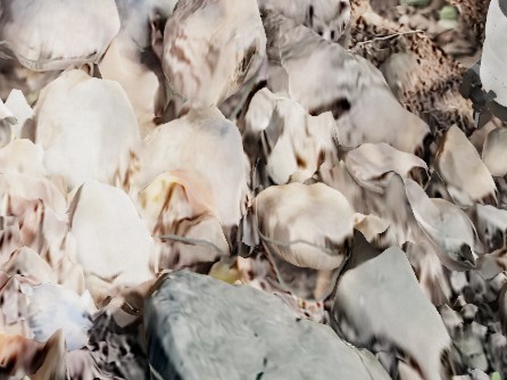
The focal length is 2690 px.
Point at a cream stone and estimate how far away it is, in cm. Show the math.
Pixel: (323, 240)
Endpoints: (256, 226), (352, 226)
Apparent size = 352 − 256 = 96 px
True size ≈ 10.3 cm
Distance = focal length × true size / apparent size = 2690 × 10.3 / 96 = 288.6 cm
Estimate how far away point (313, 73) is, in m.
3.051
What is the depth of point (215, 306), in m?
2.748
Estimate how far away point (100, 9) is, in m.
3.022
